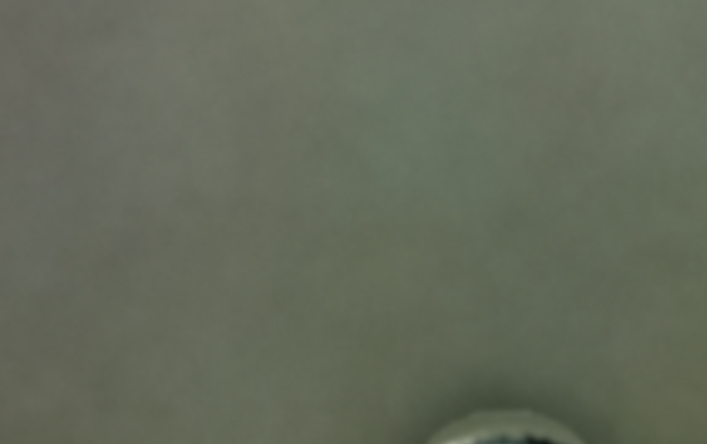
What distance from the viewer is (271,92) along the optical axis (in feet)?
0.318

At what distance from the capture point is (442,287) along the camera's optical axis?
0.105 meters

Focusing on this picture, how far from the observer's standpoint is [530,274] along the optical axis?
10.4 cm

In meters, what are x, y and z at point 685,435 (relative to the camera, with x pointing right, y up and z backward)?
(0.019, -0.013, -0.112)

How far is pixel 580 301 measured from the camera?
10.5 cm

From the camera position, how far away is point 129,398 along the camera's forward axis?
11.2cm

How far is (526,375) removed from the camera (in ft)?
0.358

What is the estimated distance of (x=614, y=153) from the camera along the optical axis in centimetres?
9.8

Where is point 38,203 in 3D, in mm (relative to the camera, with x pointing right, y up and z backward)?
(-17, 1, -102)

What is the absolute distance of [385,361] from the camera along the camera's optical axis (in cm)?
10.9

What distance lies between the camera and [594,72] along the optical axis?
95 millimetres

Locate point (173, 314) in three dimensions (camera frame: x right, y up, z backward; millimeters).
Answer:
(-10, -5, -107)
